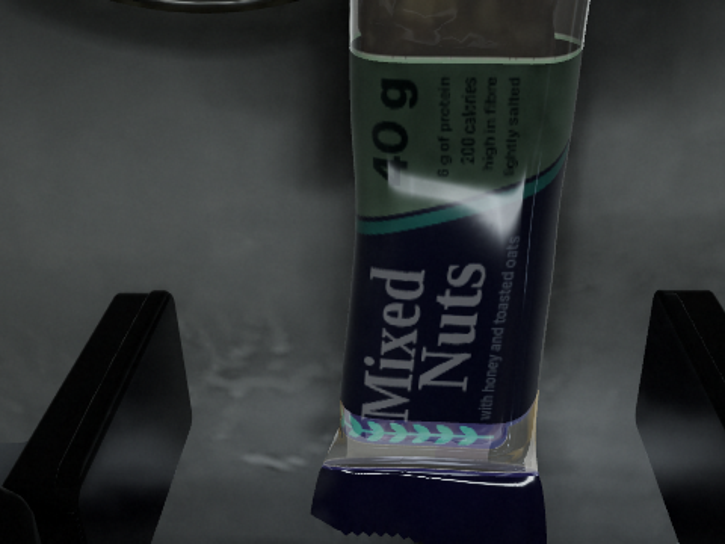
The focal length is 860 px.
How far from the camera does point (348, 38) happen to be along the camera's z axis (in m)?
0.14

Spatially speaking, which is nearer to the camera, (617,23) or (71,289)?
(617,23)

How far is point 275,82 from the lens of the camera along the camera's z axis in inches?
5.60

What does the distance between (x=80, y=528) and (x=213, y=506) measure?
0.359ft

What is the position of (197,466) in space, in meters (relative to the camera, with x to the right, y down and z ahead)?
(-0.034, 0.040, 0.180)

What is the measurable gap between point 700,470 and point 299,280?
0.09 m

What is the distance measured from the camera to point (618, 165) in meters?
0.14

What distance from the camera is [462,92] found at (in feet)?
0.40

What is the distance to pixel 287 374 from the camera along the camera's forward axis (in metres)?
0.17

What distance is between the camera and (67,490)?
0.258 ft

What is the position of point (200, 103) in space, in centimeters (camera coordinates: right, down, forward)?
(-2.7, -2.8, 14.4)

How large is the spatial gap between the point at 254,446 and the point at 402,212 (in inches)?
2.79

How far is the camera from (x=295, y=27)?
0.14 m

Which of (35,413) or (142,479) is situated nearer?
(142,479)

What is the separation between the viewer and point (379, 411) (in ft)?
0.49

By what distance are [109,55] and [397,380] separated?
0.232ft

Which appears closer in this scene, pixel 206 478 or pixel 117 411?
pixel 117 411
